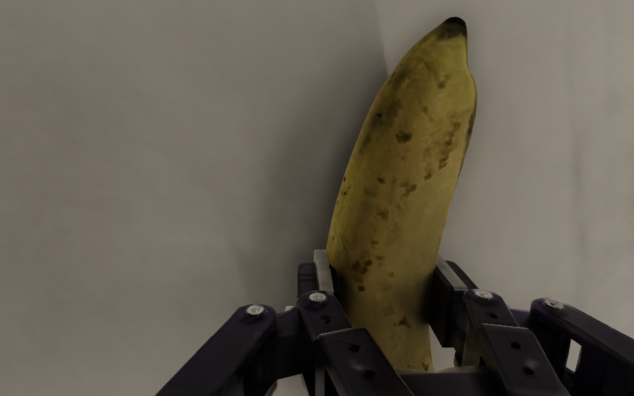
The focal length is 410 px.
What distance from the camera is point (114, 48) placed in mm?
157

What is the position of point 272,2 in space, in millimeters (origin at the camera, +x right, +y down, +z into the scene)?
(-17, -75, 156)

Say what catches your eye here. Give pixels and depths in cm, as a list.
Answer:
- banana (421, 100): 12.5 cm

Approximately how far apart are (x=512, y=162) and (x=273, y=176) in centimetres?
10.5

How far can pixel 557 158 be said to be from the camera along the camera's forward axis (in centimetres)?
18.1

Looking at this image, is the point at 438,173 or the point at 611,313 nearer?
the point at 438,173

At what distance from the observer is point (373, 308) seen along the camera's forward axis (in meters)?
0.140

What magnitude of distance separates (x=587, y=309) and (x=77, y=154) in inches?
9.71

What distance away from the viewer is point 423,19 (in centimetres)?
16.2

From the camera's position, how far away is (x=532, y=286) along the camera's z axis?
0.198 metres

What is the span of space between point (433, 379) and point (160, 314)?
0.459ft

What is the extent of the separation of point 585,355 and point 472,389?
4.7cm

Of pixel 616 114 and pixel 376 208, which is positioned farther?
pixel 616 114

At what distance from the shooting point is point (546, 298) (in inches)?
4.88

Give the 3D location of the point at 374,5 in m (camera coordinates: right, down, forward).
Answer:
(0.022, -0.074, 0.159)

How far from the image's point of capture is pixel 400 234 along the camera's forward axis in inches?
5.22

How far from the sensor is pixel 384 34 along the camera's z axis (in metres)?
0.162

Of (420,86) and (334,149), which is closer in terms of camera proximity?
(420,86)
